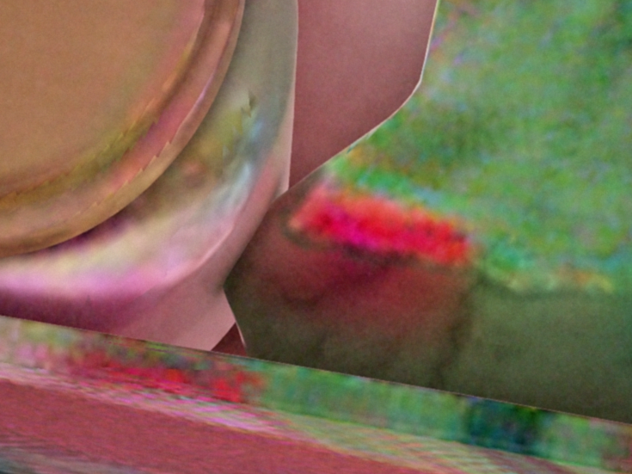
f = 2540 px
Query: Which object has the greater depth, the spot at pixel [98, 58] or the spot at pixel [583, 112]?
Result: the spot at pixel [583, 112]
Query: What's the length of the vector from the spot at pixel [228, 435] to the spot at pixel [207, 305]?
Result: 37 millimetres
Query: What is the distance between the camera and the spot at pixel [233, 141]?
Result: 388 millimetres
